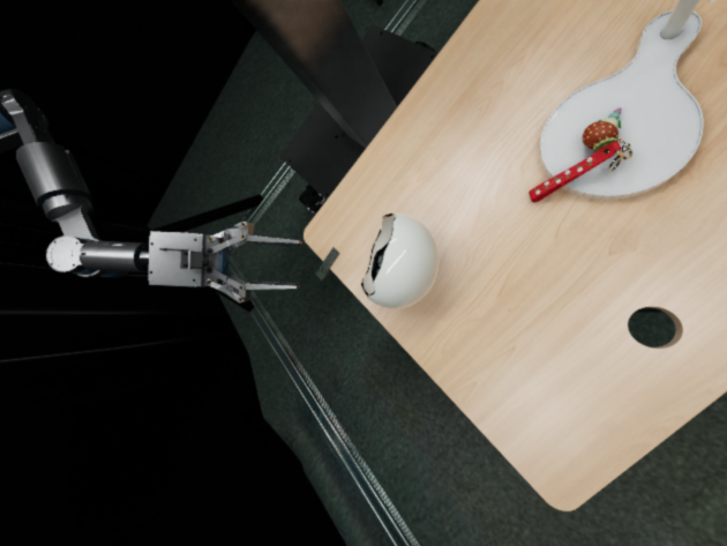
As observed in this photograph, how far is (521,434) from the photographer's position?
0.404m

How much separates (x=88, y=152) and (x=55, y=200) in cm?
165.4

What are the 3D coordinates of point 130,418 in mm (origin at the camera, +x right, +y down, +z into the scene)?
(-776, 485, 993)

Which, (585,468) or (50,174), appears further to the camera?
(50,174)

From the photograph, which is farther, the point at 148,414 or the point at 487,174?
the point at 148,414

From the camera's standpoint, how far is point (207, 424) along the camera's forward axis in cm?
118.6

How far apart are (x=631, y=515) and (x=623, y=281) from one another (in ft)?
2.845

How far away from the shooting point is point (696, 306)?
34.7cm

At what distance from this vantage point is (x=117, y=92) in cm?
160.3

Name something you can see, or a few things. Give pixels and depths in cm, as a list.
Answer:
- white egg shaped bowl [390,269]: 38.6 cm
- keychain [593,137]: 37.8 cm

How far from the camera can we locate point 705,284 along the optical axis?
1.137ft

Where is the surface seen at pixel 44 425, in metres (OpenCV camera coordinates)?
(-0.881, 0.421, 0.821)

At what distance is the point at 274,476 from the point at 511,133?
1.349 m

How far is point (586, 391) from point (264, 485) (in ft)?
3.817

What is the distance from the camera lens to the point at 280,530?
3.399 feet

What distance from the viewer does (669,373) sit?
0.349m

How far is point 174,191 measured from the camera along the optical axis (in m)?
1.990

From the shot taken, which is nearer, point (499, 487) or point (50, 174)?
point (50, 174)
